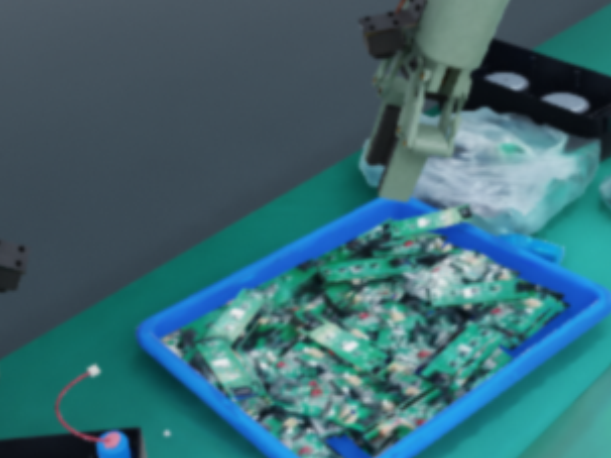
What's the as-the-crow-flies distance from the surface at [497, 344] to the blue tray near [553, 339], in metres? 0.045m
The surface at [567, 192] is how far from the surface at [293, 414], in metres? 0.393m
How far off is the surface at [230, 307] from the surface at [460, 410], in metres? 0.224m
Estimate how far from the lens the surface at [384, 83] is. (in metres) 0.720m
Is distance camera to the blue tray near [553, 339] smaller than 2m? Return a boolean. True
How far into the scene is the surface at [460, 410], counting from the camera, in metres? 0.731m
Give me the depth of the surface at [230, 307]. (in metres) 0.846m
